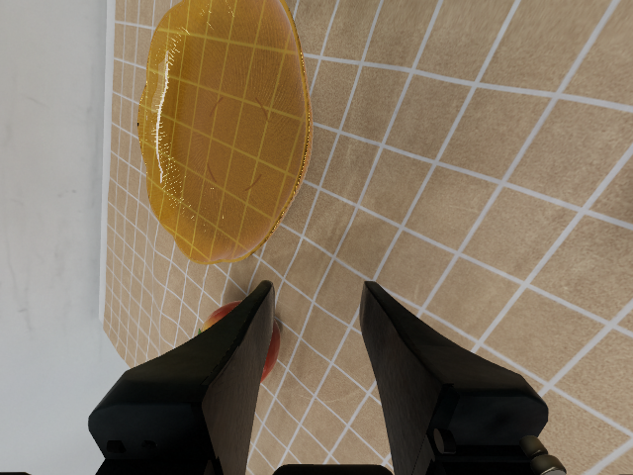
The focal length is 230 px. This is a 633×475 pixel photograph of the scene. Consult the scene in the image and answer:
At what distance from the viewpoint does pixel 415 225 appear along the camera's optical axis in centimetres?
16.2

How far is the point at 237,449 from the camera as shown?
0.068m

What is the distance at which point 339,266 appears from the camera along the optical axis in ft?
0.645

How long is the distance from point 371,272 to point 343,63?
161mm

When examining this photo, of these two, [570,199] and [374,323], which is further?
[570,199]

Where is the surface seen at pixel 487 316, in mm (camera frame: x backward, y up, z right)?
(-151, -51, 110)

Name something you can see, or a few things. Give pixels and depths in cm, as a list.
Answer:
- orange clear plate (217, 201): 27.2 cm

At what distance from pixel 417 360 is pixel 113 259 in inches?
23.37

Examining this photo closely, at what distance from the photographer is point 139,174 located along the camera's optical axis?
368 millimetres

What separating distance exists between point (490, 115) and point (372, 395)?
0.734 feet

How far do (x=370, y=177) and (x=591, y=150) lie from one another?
0.376 feet

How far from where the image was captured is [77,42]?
14.02 inches

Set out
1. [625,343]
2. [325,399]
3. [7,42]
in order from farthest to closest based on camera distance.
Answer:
[7,42] → [325,399] → [625,343]

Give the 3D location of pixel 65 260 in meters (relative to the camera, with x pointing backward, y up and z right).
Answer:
(-0.470, -0.047, -0.504)

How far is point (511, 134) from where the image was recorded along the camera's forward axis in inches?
5.17

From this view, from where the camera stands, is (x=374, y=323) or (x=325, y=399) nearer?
(x=374, y=323)

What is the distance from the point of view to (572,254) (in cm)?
12.7

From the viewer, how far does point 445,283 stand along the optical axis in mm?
158
